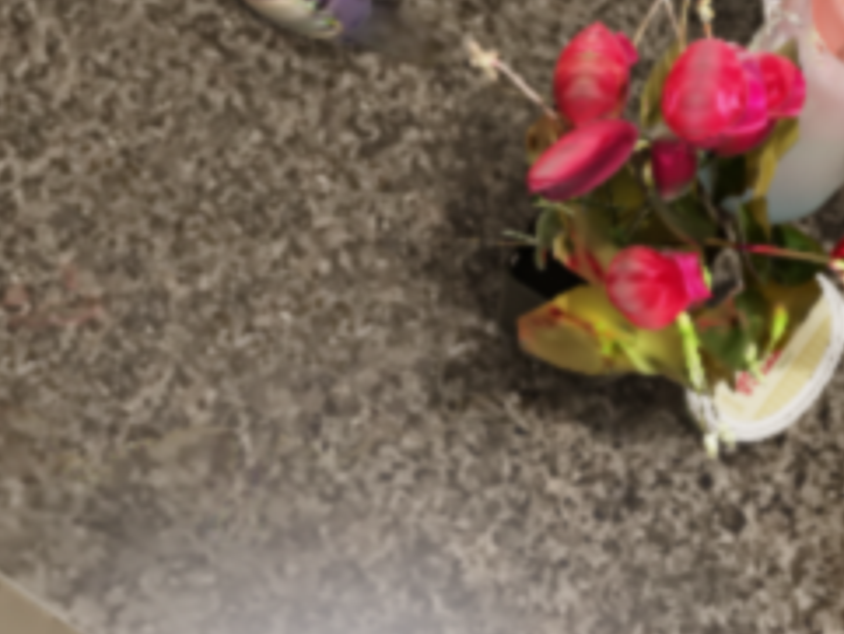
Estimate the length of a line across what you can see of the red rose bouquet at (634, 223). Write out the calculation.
Real span ≈ 21.8 cm
Endpoints: (497, 313), (798, 117)
Span in pixels = √((798 − 497)² + (313 − 117)²) = 359 px
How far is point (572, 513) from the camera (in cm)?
128.0
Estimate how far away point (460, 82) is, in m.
1.362
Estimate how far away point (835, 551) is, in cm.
128.9
